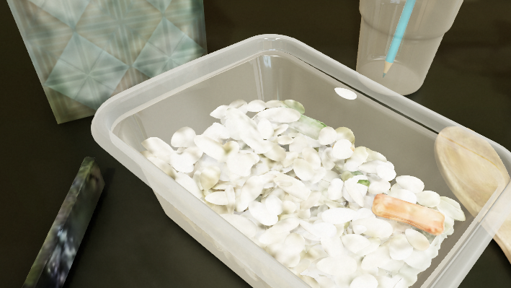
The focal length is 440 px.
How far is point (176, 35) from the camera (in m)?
0.305
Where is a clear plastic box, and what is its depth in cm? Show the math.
Pixel: (201, 96)
Opposite edges: (228, 267), (364, 76)
Size in the image = √((364 - 228)² + (267 - 76)²) = 234 px
True size ≈ 13.2 cm
Distance = focal length × true size / size in the image = 440 × 13.2 / 234 = 24.8 cm
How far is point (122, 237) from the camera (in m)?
0.245
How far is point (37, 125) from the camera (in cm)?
30.1
